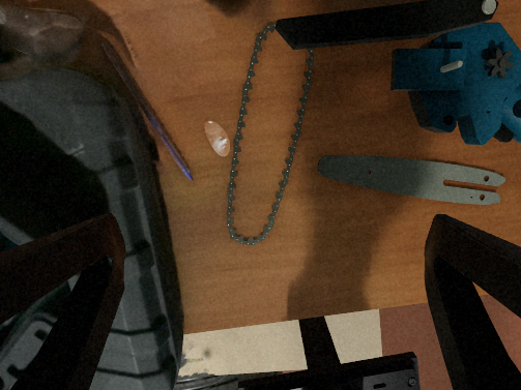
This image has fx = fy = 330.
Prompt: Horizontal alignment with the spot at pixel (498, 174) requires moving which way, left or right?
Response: Pretty sure it's right.

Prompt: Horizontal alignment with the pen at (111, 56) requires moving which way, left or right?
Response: Pretty sure it's left.

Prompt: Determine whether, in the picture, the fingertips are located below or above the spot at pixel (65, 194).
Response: The fingertips appear below the spot at pixel (65, 194) in the picture.

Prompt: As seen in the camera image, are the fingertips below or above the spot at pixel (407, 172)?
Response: In the camera image, the fingertips are below the spot at pixel (407, 172).

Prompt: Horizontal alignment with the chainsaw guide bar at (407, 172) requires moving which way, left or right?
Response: Pretty sure it's right.

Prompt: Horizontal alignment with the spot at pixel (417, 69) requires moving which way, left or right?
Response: Pretty sure it's right.

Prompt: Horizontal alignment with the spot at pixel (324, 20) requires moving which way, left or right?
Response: Pretty sure it's right.

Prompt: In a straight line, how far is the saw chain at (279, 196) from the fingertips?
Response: Approximately 0.251 metres.

